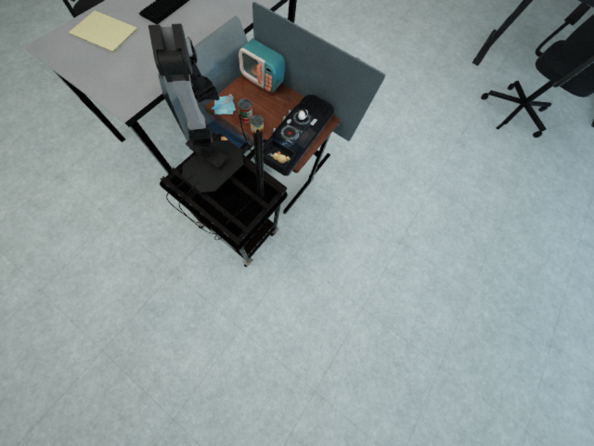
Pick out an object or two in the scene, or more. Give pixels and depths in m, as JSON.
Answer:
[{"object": "black toy stove", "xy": [298, 142], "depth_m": 1.043}, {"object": "teal toy microwave", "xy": [258, 63], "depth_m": 1.061}]

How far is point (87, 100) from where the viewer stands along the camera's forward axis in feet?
4.36

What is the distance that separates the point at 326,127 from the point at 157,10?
1185mm

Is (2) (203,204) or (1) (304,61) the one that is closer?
(2) (203,204)

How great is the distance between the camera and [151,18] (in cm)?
116.6

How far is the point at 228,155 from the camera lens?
99.6 cm

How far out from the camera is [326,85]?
42.45 inches

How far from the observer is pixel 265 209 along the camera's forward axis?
0.99 metres

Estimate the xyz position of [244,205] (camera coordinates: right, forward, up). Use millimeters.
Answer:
(-245, 993, 85)

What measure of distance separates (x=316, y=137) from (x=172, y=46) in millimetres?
678

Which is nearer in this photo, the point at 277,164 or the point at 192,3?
the point at 277,164

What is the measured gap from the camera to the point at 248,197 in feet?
3.31

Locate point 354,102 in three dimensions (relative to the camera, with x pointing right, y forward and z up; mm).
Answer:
(268, 1074, 581)

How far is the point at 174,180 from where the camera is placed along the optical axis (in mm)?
982

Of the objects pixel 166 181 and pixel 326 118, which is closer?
pixel 166 181

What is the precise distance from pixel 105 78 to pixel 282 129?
93.5 centimetres

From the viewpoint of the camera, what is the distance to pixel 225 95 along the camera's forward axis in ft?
3.69

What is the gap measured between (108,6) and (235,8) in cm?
72.4
